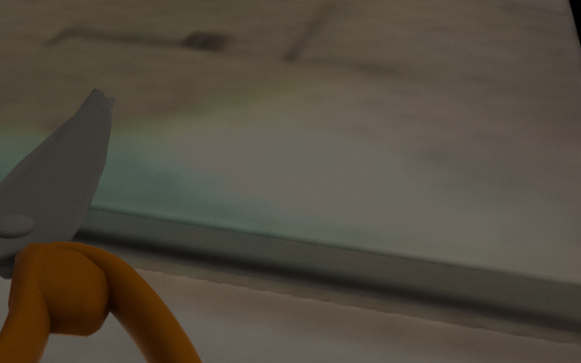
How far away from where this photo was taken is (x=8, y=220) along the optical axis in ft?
0.57

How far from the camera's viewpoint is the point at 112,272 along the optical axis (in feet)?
0.51

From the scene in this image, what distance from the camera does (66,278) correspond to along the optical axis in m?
0.15

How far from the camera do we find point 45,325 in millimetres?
145

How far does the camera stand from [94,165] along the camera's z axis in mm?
201

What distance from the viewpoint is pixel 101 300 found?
151 mm

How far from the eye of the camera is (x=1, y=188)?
193 millimetres

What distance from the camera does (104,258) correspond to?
15.9 cm

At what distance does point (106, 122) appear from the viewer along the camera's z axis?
225 millimetres
